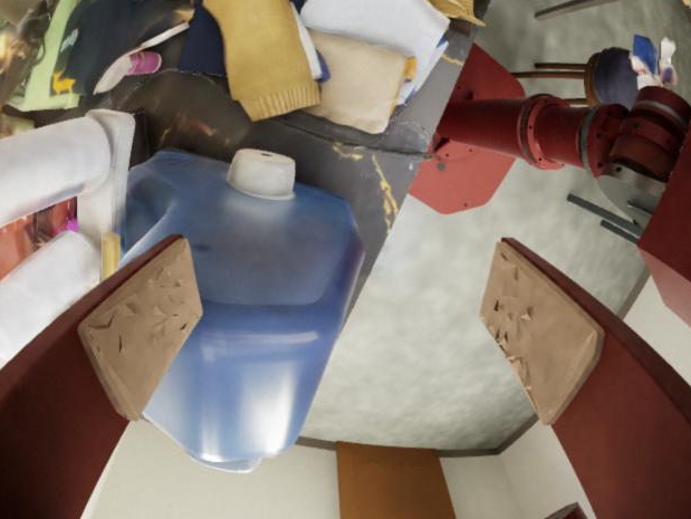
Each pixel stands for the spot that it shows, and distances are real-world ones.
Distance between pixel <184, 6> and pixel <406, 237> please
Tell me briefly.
Roughly 115.0 centimeters.

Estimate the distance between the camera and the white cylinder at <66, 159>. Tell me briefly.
Around 12.1 centimeters.

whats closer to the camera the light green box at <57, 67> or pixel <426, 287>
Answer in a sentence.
The closer one is the light green box at <57, 67>.

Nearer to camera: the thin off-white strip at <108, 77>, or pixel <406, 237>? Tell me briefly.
Going with the thin off-white strip at <108, 77>.

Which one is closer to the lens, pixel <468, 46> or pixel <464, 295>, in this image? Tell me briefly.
Pixel <468, 46>.

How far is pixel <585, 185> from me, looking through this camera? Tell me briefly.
Depth: 121.1 centimeters.

